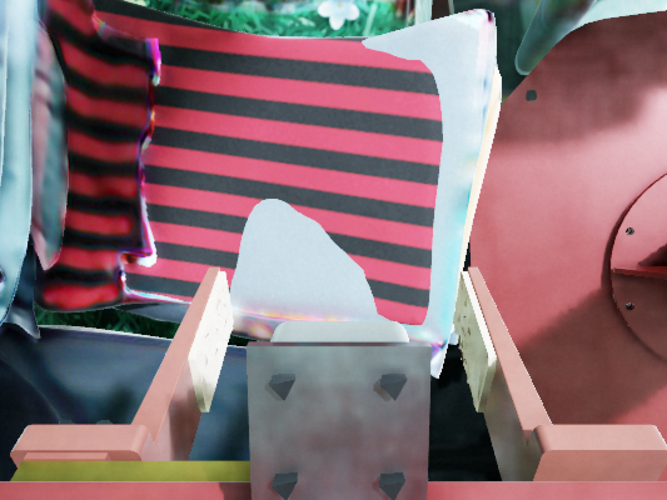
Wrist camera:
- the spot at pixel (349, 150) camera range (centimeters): 30
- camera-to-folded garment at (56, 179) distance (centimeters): 33
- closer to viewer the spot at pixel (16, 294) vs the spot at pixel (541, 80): spot at pixel (16, 294)
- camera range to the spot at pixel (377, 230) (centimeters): 31
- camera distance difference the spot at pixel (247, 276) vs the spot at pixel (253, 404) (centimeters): 27
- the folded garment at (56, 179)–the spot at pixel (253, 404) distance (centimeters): 31
